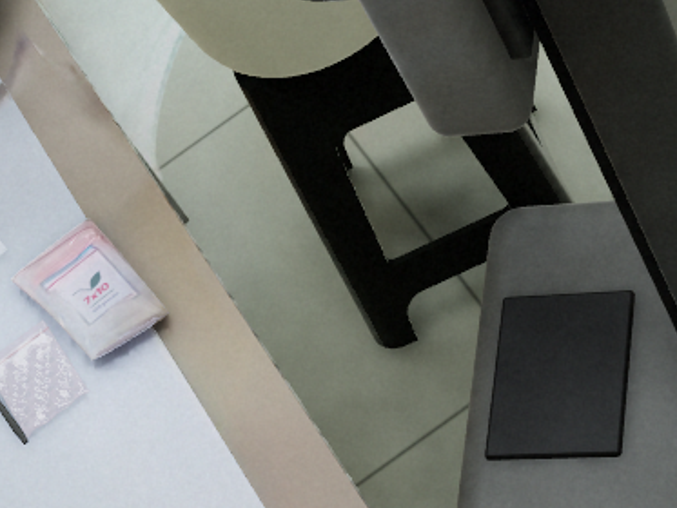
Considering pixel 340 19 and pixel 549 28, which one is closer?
pixel 549 28

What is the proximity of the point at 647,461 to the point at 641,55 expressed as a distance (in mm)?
653

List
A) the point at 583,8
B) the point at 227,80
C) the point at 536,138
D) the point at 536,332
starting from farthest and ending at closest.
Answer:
1. the point at 227,80
2. the point at 536,138
3. the point at 536,332
4. the point at 583,8

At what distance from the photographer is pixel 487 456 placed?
2.469 m

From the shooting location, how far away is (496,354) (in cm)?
253.9

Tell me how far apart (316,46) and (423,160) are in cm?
62.1

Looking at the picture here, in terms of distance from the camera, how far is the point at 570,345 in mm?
2503

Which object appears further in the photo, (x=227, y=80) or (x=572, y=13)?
(x=227, y=80)

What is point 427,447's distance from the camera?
9.020 feet

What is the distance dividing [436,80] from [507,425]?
0.680 metres

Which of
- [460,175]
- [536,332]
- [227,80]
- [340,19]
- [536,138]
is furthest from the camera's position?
[227,80]

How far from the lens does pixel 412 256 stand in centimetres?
271.6

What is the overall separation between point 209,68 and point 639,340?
93.3 cm

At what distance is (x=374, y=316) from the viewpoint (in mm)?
2786

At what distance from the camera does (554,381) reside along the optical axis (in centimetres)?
248.6

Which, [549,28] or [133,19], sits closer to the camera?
[549,28]

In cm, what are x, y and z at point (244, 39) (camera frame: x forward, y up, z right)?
(235.7, 22.0, -9.7)

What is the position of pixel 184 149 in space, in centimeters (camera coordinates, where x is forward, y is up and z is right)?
(312.7, 14.2, -21.0)

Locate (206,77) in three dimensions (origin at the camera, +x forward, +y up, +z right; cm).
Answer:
(318.2, 24.5, -18.3)

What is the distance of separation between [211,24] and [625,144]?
1.745ft

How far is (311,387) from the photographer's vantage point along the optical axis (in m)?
2.852

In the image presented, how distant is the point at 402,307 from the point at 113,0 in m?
0.801

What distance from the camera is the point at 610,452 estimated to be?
2420 millimetres
